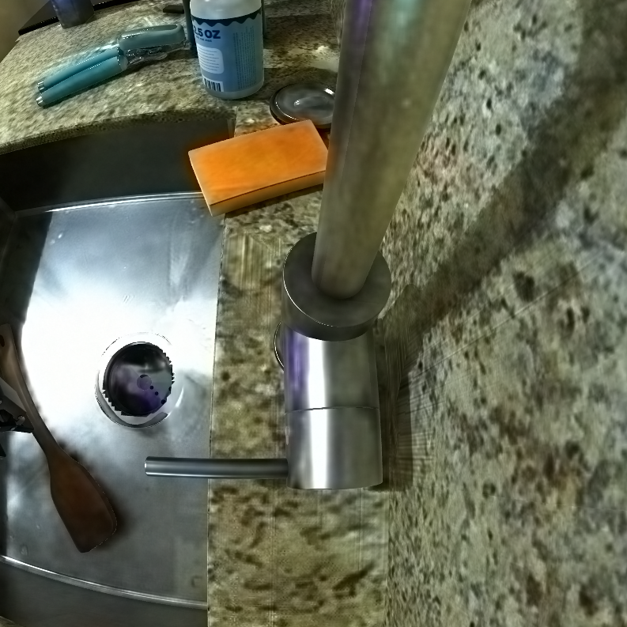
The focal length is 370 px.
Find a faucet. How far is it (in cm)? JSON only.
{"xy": [316, 331], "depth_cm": 16.4}
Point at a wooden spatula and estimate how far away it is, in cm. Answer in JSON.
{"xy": [91, 525], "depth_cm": 34.9}
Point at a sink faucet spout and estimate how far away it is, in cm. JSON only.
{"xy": [398, 1], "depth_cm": 4.1}
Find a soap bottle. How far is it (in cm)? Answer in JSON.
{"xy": [69, 1], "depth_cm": 37.7}
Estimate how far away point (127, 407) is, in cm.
42.1
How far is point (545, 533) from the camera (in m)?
0.076
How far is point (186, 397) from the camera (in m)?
0.410
